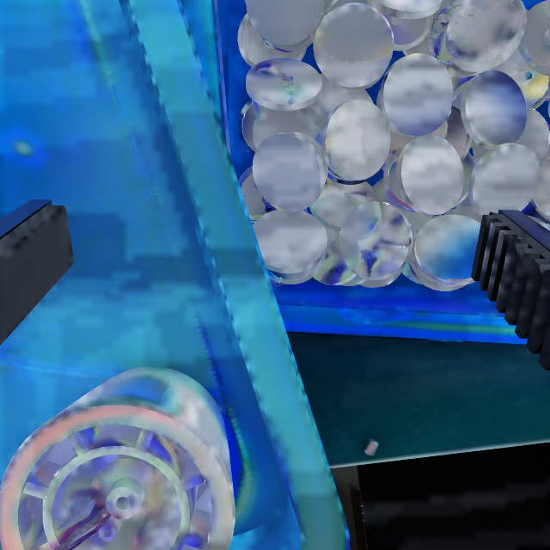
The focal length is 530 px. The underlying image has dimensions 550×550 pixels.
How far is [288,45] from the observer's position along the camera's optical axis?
0.773 feet

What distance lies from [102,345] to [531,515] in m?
0.712

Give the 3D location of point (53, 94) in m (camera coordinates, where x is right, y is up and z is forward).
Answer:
(-0.072, 0.059, 0.171)

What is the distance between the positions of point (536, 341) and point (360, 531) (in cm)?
92.5

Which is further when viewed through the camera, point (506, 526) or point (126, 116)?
point (506, 526)

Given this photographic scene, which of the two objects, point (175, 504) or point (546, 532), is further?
point (546, 532)

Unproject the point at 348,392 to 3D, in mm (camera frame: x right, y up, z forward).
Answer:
(37, -59, 265)

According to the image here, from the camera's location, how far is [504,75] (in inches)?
8.65

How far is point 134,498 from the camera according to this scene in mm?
140

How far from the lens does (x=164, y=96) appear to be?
142 mm

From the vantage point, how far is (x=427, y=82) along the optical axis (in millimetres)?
215

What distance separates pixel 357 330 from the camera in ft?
0.778

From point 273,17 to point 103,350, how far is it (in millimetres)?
151

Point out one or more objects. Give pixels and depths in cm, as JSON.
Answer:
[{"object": "round disc", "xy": [506, 116], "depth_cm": 21.9}]

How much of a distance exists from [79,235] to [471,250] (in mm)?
152

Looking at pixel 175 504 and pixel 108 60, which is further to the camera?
pixel 108 60

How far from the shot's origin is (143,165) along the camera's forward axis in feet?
0.571

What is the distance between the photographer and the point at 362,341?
263 millimetres
